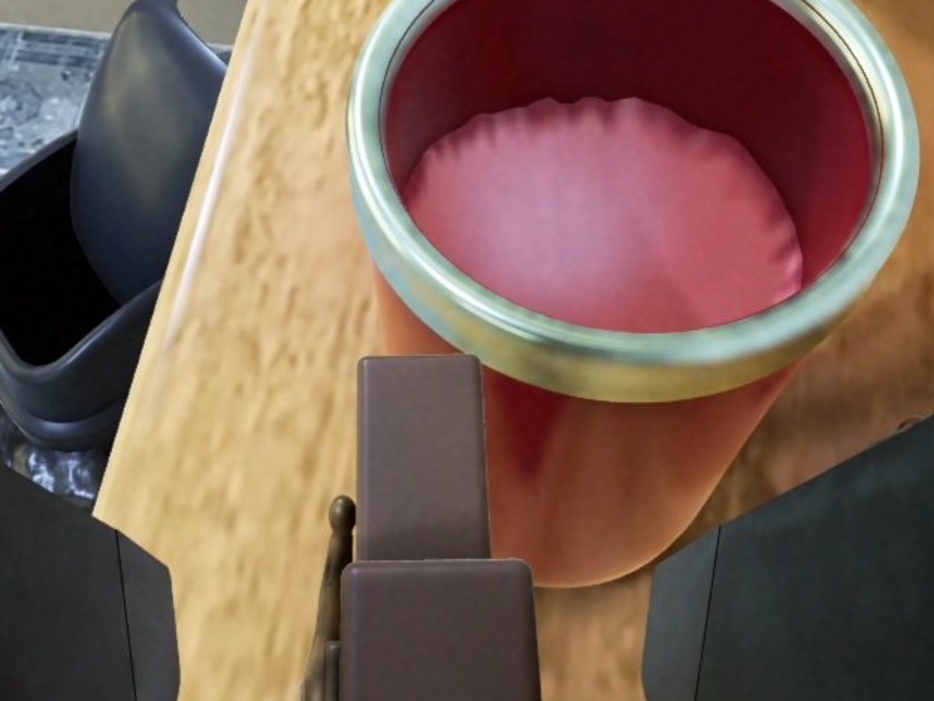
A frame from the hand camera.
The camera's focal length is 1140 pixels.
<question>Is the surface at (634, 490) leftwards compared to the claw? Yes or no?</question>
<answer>no</answer>
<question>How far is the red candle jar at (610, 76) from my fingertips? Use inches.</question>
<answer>about 4.7 in</answer>
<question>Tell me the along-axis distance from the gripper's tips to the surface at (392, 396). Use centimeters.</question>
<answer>about 1.9 cm</answer>
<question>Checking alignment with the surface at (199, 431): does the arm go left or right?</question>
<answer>left</answer>
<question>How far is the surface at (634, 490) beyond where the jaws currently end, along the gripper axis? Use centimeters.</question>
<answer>about 7.5 cm</answer>
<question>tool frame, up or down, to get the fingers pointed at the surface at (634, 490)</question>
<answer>down</answer>
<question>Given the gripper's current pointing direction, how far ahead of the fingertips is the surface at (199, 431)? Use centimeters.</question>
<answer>about 14.8 cm</answer>
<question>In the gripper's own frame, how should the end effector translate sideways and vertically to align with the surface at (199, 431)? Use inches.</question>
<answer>left 1.8 in and down 2.6 in</answer>
